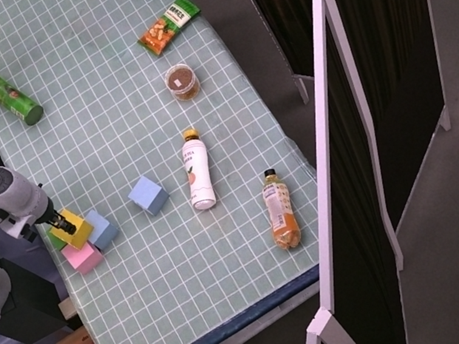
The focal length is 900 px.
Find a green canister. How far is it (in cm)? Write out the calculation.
Location: (9, 101)
Edges: (6, 109), (19, 91)
Size in pixels = √((19 − 6)² + (109 − 91)²) = 22 px
Actual size ≈ 6.5 cm
Depth = focal length × actual size ÷ size in pixels = 900 × 6.5 ÷ 22 = 265.9 cm
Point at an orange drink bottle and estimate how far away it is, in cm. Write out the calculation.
Location: (279, 223)
Edges: (269, 214), (291, 208)
Size in pixels = √((291 − 269)² + (214 − 208)²) = 23 px
Actual size ≈ 5.6 cm
Depth = focal length × actual size ÷ size in pixels = 900 × 5.6 ÷ 23 = 219.1 cm
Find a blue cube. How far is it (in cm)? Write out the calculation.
Location: (147, 189)
Edges: (135, 186), (163, 205)
Size in pixels = √((163 − 135)² + (205 − 186)²) = 34 px
Actual size ≈ 9.4 cm
Depth = focal length × actual size ÷ size in pixels = 900 × 9.4 ÷ 34 = 248.8 cm
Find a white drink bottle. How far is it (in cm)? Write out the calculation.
Location: (190, 152)
Edges: (191, 135), (205, 208)
Size in pixels = √((205 − 191)² + (208 − 135)²) = 74 px
Actual size ≈ 20.7 cm
Depth = focal length × actual size ÷ size in pixels = 900 × 20.7 ÷ 74 = 251.8 cm
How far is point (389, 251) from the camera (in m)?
2.525
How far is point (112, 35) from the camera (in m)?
2.701
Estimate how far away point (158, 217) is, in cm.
243.6
